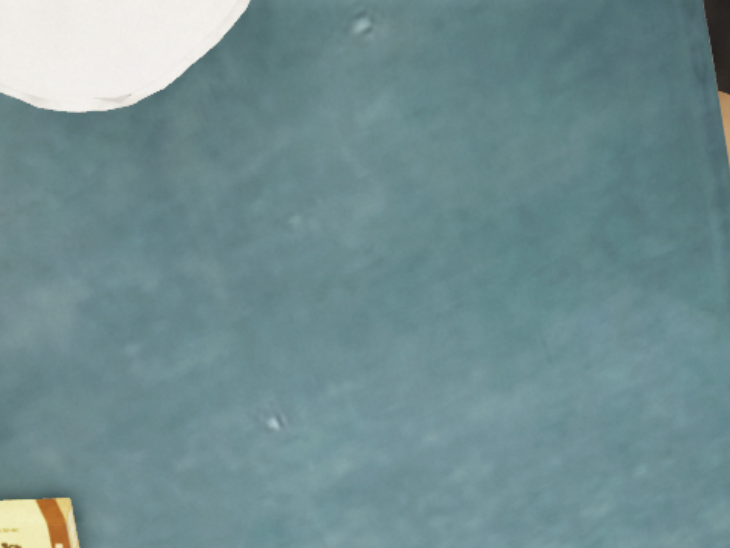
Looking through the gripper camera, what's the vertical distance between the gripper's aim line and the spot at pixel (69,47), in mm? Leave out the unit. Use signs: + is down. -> -15
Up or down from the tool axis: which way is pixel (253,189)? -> down
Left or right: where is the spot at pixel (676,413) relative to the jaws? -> right
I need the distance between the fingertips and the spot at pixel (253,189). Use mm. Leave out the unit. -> 322
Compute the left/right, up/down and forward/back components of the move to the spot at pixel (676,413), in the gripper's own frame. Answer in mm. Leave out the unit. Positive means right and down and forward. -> 228, 195, 313
